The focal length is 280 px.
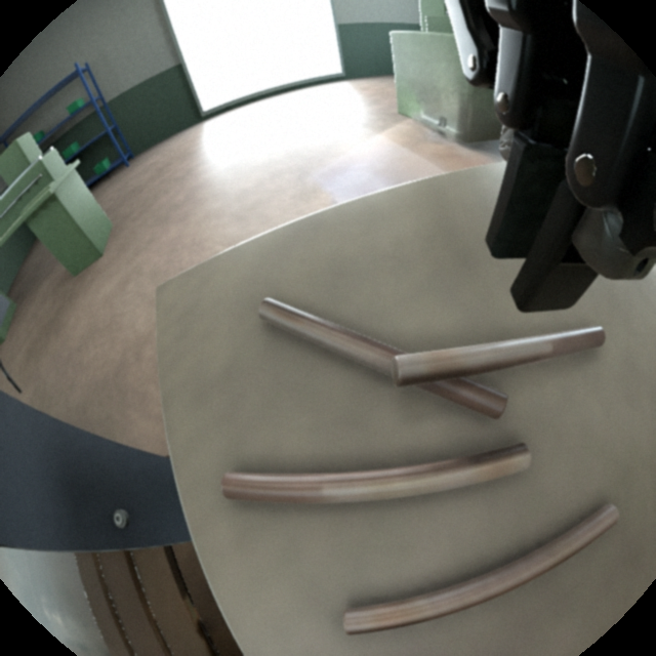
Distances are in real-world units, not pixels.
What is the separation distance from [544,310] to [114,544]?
1.214 ft

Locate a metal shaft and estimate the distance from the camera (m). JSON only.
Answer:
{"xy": [520, 350], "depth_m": 0.100}

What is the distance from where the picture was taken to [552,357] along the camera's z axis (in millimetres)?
102

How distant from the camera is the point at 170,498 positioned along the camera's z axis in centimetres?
30.8

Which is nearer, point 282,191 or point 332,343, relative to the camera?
point 332,343

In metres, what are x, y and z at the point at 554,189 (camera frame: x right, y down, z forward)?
(0.056, -0.035, 0.049)

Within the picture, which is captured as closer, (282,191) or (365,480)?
(365,480)

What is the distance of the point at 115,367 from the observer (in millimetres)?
1045

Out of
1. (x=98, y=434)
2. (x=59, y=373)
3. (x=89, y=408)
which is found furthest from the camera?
(x=59, y=373)

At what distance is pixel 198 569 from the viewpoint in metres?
0.50

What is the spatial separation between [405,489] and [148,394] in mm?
1153

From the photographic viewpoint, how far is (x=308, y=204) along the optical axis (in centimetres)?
141.2

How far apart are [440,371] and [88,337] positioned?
1.75 metres

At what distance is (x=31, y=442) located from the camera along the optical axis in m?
0.14

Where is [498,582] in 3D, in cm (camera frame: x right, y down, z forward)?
(6.3, 9.4, 6.0)

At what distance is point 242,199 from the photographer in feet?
5.13

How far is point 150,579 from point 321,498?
91.6cm

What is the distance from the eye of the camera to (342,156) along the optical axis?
5.554 feet
